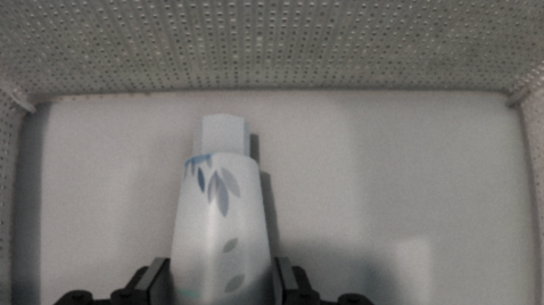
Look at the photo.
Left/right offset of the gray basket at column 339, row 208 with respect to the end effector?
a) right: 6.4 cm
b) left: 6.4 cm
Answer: a)
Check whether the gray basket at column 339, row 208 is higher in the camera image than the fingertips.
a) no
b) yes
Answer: b)
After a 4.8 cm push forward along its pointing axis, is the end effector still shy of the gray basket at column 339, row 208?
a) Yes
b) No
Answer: b)
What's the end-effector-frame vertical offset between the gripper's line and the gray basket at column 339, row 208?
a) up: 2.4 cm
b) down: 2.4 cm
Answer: a)
